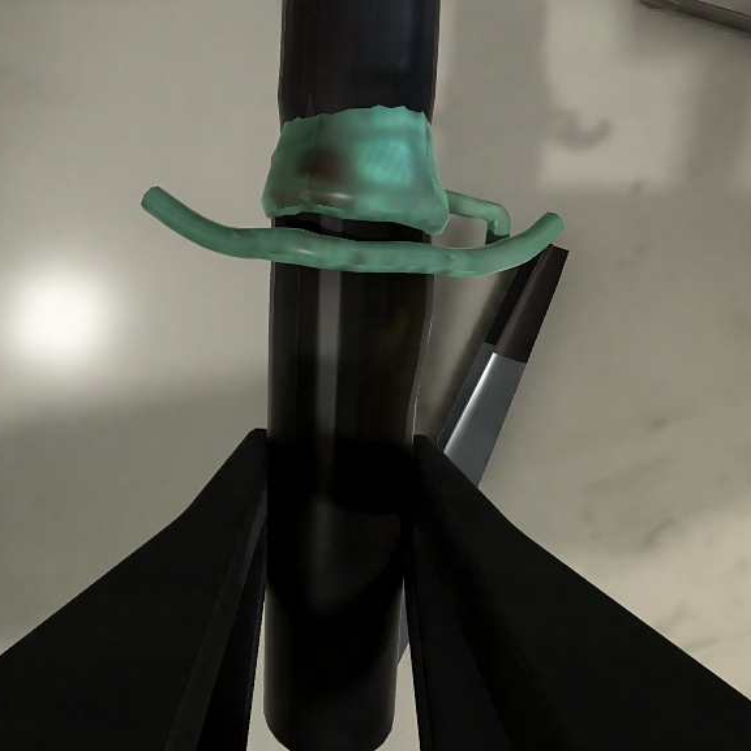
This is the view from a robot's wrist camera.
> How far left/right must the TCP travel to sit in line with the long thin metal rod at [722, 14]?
9.0 centimeters right
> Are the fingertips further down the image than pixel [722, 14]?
Yes
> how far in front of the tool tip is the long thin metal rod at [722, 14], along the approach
About 10.5 centimeters
